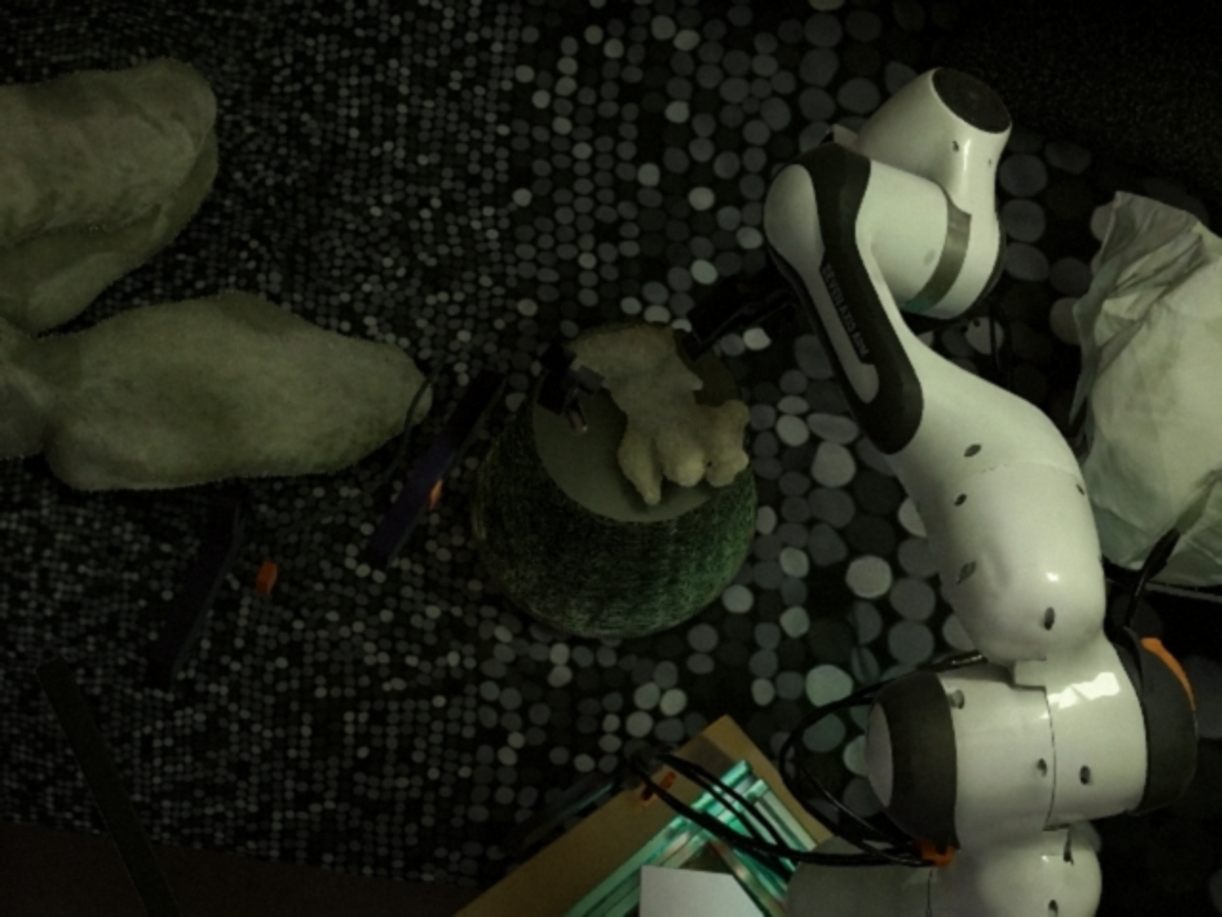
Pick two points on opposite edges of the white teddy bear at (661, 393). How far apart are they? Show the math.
True span ≈ 14.3 cm
Edges: (628, 328), (705, 477)
Span in the image = √((705 − 628)² + (477 − 328)²) = 168 px
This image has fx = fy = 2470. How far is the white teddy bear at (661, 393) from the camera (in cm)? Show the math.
Depth = focal length × true span ÷ span in the image = 2470 × 14.3 ÷ 168 = 210.2 cm
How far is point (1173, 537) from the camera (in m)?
1.73
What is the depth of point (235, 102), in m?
2.59
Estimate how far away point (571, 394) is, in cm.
192.8
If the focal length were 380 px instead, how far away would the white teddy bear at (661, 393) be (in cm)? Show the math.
Depth = focal length × true span ÷ span in the image = 380 × 14.3 ÷ 168 = 32.3 cm
